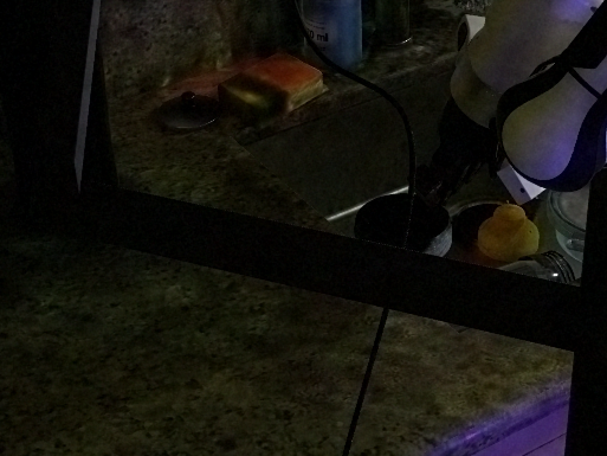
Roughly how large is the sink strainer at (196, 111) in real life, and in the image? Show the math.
Physical size ≈ 6.9 cm
Edge pixels: (157, 111), (222, 111)
Size in the image = 222 − 157 = 65 px
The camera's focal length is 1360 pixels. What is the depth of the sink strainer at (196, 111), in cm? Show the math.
Distance = focal length × physical size ÷ size in the image = 1360 × 6.9 ÷ 65 = 144.4 cm
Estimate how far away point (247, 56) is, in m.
1.535
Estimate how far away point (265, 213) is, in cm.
128.2
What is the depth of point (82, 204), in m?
0.614
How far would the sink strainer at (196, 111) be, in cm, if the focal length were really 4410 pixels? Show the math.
Distance = focal length × physical size ÷ size in the image = 4410 × 6.9 ÷ 65 = 468.1 cm
